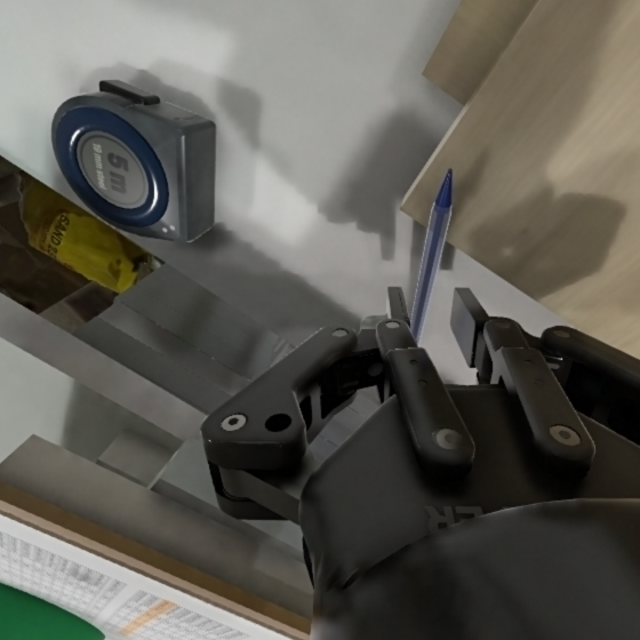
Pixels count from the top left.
How far into the scene is the blue pen @ (441,207), counting from the camera?
12.5 centimetres
depth check: the spot at (496,636) beyond the spot at (550,438)?
Nope
What distance separates the blue pen @ (441,207) from the spot at (496,636)?
12.3 centimetres
